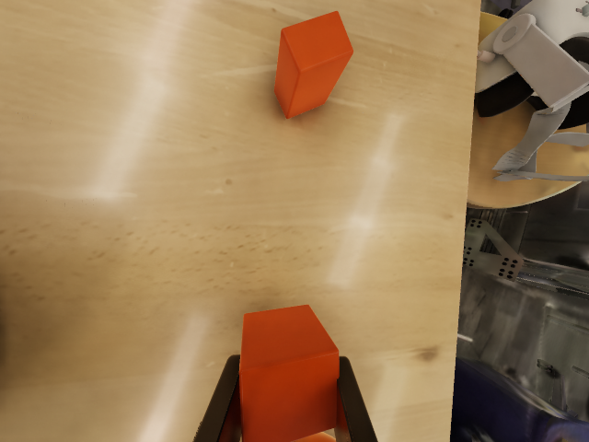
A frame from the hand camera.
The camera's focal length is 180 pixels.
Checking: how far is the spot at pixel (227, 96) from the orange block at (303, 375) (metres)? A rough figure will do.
0.14 m
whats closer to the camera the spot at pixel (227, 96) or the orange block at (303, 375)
The orange block at (303, 375)
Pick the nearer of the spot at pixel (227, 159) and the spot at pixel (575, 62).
The spot at pixel (227, 159)
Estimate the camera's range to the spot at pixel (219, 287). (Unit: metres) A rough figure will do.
0.11 m
